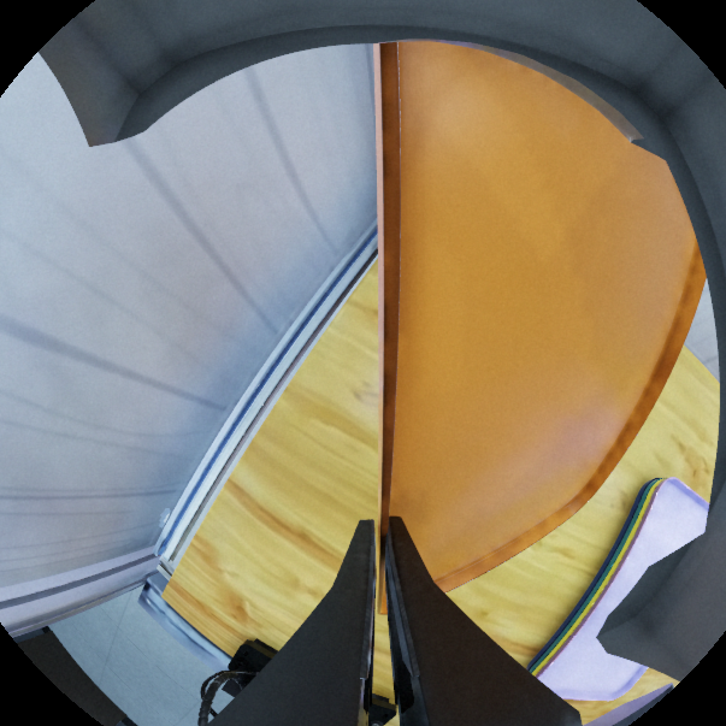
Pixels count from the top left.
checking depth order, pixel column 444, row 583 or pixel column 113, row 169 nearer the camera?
pixel column 113, row 169
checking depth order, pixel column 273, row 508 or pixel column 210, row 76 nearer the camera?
pixel column 210, row 76
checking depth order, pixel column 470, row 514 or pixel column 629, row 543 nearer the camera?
pixel column 470, row 514
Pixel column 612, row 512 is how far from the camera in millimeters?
243
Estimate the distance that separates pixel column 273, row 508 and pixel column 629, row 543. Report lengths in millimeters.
389
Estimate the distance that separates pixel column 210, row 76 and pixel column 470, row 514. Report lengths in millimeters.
155
